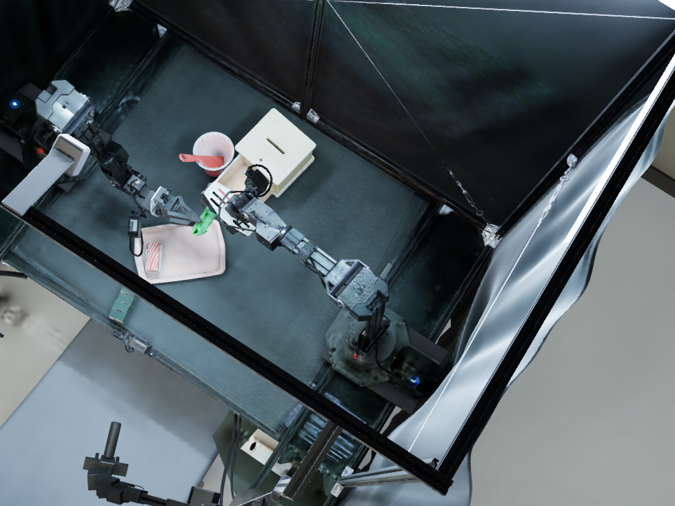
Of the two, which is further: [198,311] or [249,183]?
[198,311]

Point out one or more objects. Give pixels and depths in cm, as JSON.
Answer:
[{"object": "red utensil", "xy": [213, 163], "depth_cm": 246.9}]

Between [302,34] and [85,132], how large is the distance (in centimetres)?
53.4

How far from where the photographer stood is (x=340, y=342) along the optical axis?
7.925ft

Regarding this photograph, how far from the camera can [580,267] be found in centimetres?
125.5

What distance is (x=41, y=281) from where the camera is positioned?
7.971 ft

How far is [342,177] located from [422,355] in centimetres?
52.5

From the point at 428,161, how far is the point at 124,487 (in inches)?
41.57

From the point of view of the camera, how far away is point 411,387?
2.361 m

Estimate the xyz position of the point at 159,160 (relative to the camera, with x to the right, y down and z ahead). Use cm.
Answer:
(-46.6, -24.1, 252.7)

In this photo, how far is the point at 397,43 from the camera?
6.458 ft

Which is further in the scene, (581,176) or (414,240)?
(414,240)

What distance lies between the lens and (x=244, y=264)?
248.1 centimetres

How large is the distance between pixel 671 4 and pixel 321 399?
738 millimetres

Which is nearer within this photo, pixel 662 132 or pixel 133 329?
pixel 662 132

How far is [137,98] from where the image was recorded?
100.94 inches

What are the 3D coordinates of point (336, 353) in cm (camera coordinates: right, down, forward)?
(-0.3, 25.2, 240.8)

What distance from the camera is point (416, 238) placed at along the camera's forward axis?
2516 mm
